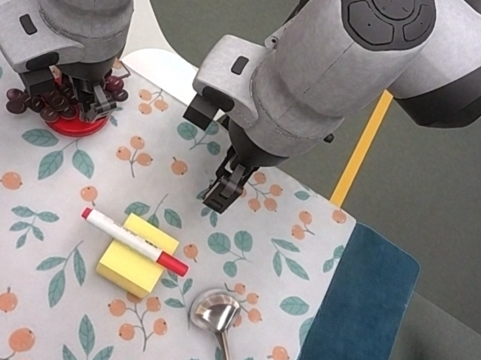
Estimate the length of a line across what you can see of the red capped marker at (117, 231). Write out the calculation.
Physical size ≈ 10.3 cm
Edges: (83, 211), (159, 256)
Apparent size = √((159 - 83)² + (256 - 211)²) = 88 px
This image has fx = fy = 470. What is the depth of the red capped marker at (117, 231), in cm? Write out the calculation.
Distance from the camera = focal length · physical size / apparent size = 470 · 10.3 / 88 = 55.0 cm
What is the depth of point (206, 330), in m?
0.60
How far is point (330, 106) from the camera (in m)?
0.35
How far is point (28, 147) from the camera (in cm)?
64.1
